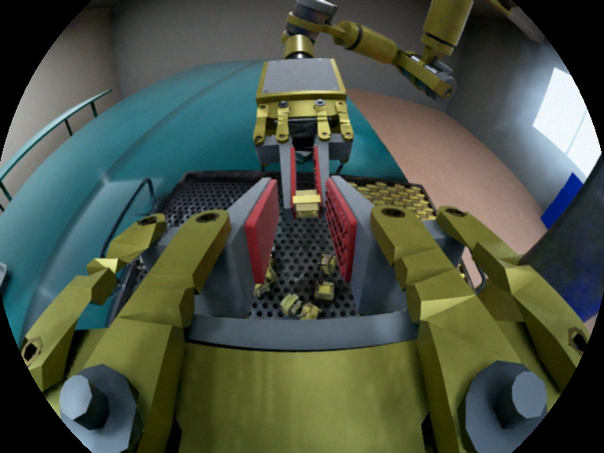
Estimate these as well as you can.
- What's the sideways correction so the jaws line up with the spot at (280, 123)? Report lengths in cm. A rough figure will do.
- For the spot at (280, 123): 2 cm left.
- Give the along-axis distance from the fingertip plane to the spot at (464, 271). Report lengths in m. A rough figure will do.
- 0.06 m more.
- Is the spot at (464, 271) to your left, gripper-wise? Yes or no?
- no
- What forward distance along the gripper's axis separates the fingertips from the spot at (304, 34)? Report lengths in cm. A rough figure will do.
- About 26 cm.
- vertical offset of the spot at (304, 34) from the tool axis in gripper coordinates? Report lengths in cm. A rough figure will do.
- You'd move 22 cm up.
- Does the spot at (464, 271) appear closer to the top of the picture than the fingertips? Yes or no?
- No.
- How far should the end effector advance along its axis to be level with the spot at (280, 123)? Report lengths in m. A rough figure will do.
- 0.09 m along the approach axis.
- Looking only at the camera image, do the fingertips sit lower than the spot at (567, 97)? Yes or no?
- Yes.
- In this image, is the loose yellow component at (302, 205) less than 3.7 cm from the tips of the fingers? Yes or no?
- yes
